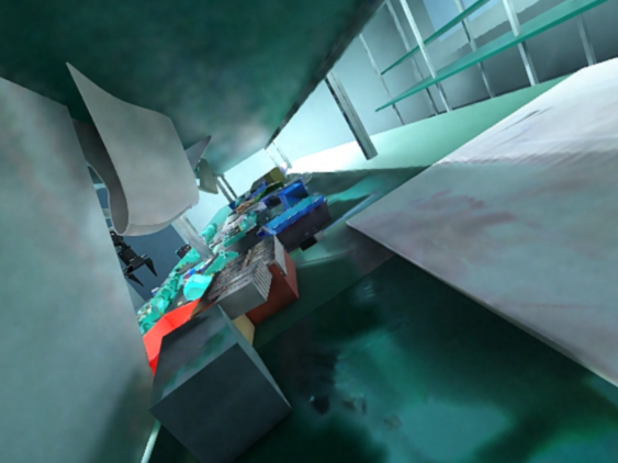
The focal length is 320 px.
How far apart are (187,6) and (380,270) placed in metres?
0.39

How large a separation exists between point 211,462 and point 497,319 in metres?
0.28

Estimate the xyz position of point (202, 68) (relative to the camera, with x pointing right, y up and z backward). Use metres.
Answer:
(-0.176, 0.271, -0.554)

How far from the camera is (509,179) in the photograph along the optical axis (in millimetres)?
455

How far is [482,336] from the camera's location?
0.26 meters

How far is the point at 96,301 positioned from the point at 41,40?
0.825 feet

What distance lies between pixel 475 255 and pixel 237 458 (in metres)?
0.31

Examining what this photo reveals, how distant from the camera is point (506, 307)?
25.9cm

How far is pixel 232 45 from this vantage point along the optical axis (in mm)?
536

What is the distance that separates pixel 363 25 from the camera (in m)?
0.79

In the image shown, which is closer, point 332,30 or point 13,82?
point 13,82

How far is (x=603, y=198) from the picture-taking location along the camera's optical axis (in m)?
0.31

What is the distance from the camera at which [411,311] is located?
33.7 centimetres

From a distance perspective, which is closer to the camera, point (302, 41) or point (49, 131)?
point (49, 131)

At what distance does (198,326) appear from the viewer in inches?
14.99

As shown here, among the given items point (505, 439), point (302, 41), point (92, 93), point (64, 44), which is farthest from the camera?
point (302, 41)

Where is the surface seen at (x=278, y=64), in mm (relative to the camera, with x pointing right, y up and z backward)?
(-74, 414, -816)

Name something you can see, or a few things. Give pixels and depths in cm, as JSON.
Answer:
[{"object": "stacked thin plates", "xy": [240, 284], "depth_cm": 44.4}, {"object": "dark grey block", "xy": [239, 405], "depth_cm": 29.0}]
